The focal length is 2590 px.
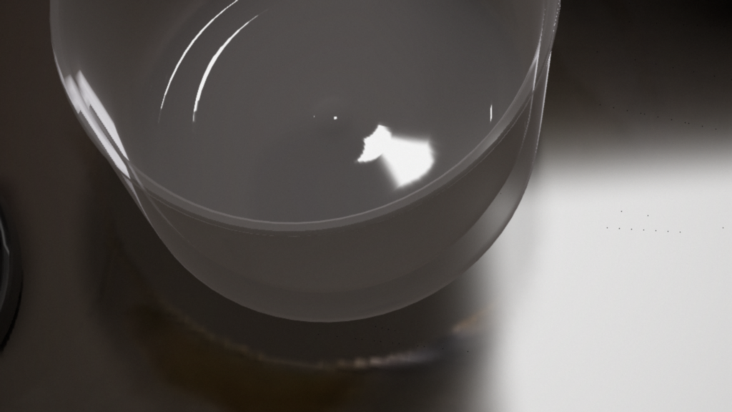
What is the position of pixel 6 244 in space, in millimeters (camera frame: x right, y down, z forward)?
(-79, 9, 570)

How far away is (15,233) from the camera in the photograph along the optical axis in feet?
1.895

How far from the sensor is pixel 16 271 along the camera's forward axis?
57.3 cm

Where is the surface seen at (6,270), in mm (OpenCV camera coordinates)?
(-79, 14, 568)

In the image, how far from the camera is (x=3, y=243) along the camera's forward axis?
570 millimetres

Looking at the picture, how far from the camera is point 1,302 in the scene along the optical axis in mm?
566

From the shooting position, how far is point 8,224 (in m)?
0.573

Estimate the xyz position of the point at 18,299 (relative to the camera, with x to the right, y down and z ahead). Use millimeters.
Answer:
(-77, 21, 576)

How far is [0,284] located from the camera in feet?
1.896

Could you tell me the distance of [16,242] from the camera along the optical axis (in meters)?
0.576

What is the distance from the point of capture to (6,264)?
0.568 metres

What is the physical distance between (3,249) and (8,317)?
15 millimetres

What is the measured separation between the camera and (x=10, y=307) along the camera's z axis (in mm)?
571
